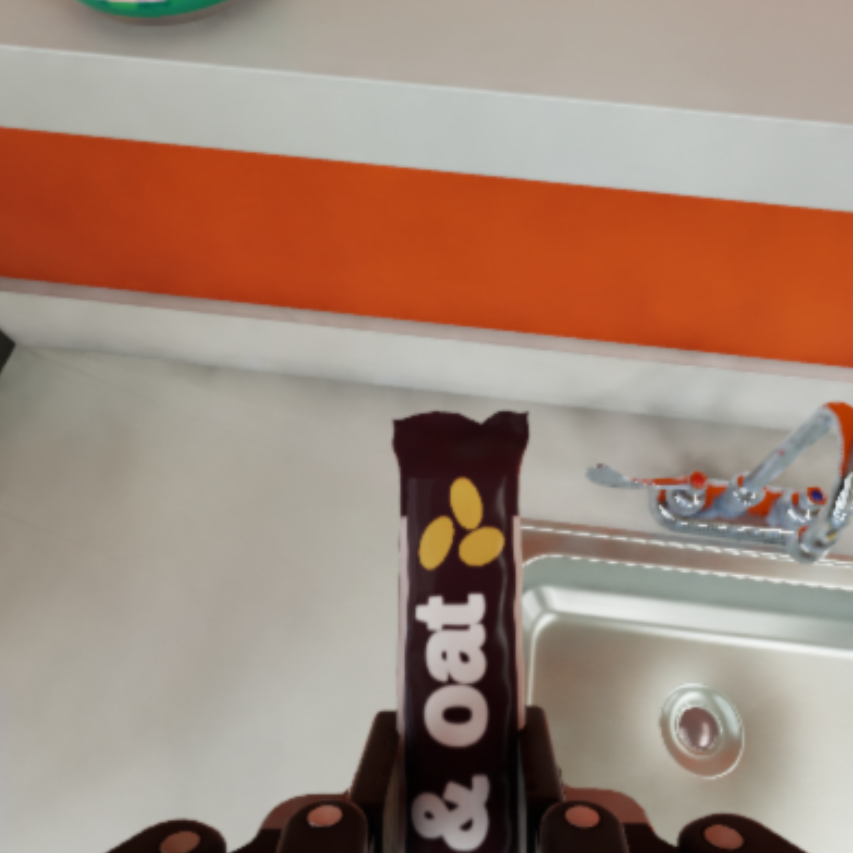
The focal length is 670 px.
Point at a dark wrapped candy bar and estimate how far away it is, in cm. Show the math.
Pixel: (453, 799)
Endpoints: (396, 706), (524, 705)
Apparent size = √((524 - 396)² + (706 - 705)²) = 128 px
Physical size ≈ 2.4 cm
Depth = focal length · physical size / apparent size = 670 · 2.4 / 128 = 12.6 cm
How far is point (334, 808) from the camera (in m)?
0.097
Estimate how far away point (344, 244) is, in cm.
53.8
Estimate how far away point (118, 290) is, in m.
0.637
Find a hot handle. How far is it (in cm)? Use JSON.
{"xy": [680, 490], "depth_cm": 60.5}
